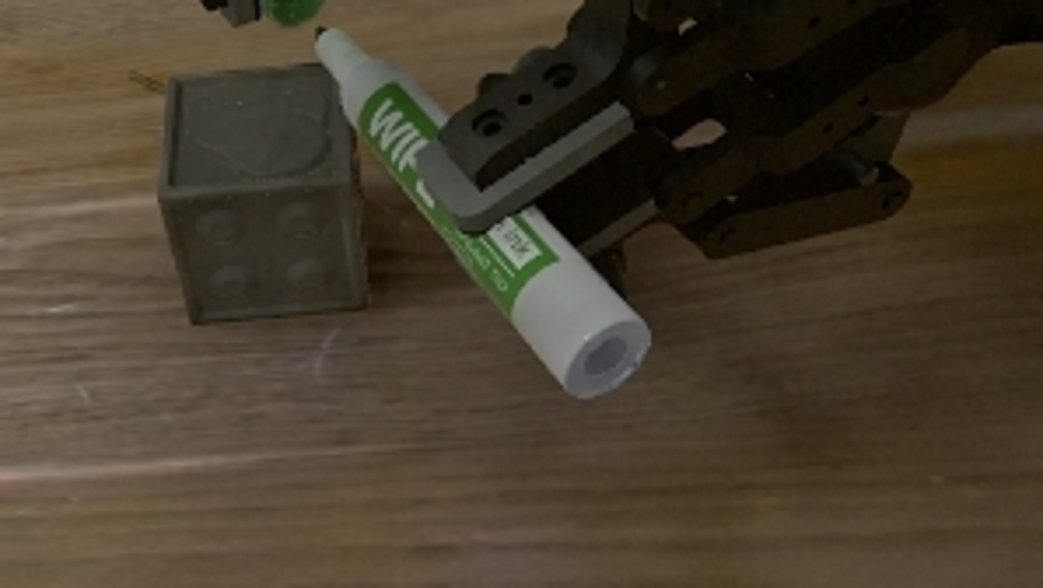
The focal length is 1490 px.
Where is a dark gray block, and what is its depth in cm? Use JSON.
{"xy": [232, 190], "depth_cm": 40.3}
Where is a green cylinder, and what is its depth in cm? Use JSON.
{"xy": [281, 1], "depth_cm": 35.5}
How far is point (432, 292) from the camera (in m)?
0.443
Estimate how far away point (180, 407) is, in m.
0.420
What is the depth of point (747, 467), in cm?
38.9
